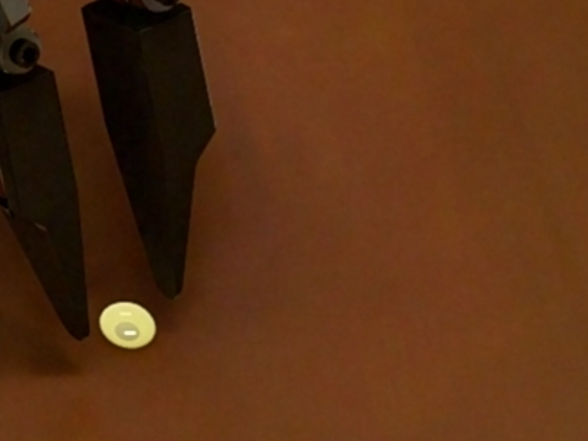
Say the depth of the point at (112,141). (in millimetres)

Approximately 1173 millimetres.

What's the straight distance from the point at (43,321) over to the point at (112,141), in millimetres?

It comes to 39 millimetres.

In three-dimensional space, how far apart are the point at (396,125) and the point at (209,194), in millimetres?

About 43 millimetres, straight-line.

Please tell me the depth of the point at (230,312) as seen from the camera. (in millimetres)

It's 1188 millimetres away.

